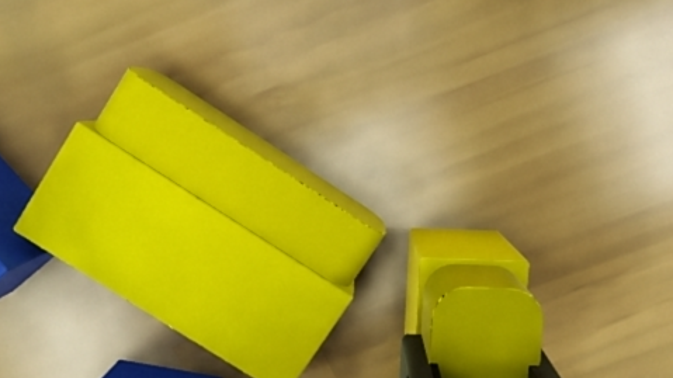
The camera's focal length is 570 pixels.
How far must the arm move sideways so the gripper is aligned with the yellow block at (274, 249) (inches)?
Close to 2.2 inches to the left.
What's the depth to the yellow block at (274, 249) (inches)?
The yellow block at (274, 249) sits about 6.6 inches away.
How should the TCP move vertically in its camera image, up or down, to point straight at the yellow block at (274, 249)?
Go up to aim at the yellow block at (274, 249).
